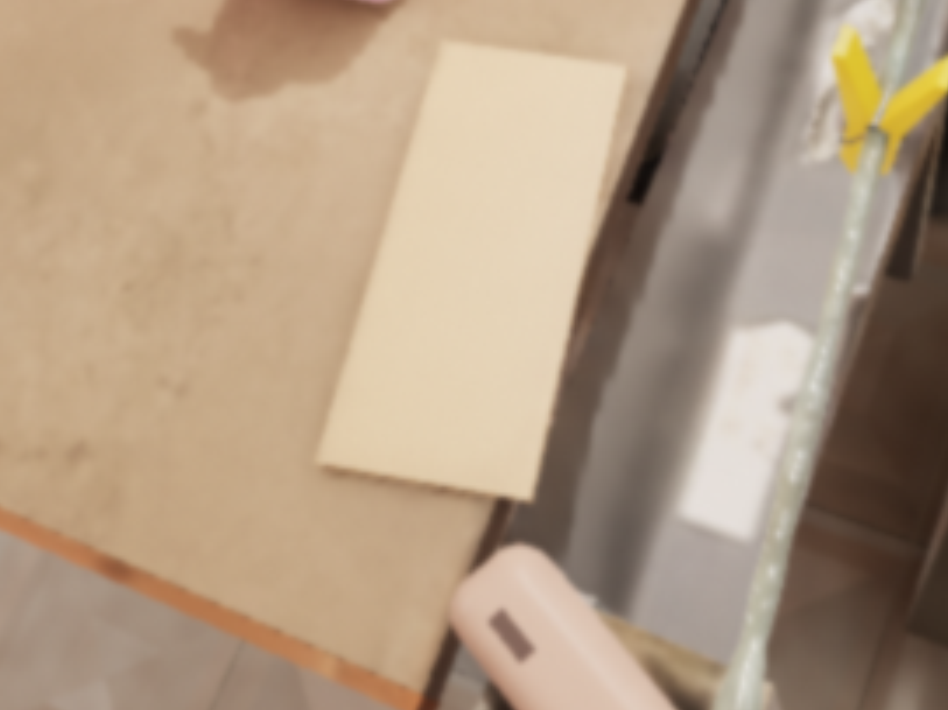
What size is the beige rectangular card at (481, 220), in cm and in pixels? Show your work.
True size ≈ 14.6 cm
Edge pixels: (423, 483), (519, 52)
Apparent size = sqrt((519 - 423)^2 + (483 - 52)^2) = 442 px
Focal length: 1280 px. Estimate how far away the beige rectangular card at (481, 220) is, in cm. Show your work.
Depth = focal length * true size / apparent size = 1280 * 14.6 / 442 = 42.3 cm
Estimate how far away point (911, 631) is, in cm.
114.9
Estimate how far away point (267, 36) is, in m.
0.464
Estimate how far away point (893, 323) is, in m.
1.280
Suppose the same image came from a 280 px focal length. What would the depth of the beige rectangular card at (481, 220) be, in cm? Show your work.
Depth = focal length * true size / apparent size = 280 * 14.6 / 442 = 9.2 cm
